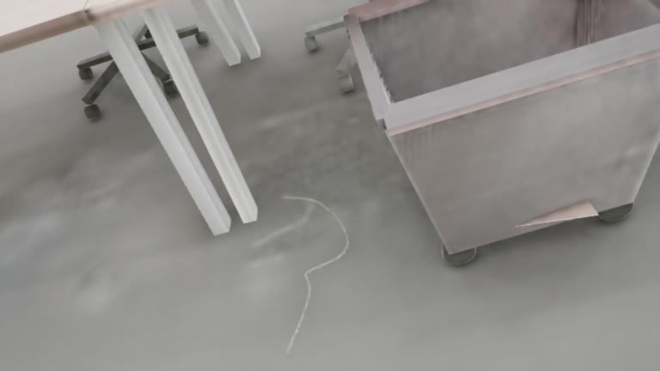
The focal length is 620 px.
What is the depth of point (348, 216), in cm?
171.0
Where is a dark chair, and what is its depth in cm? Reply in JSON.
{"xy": [94, 94], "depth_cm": 245.0}
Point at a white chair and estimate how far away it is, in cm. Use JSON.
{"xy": [311, 38], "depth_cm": 233.3}
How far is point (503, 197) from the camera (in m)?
1.28
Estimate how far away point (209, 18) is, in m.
2.28
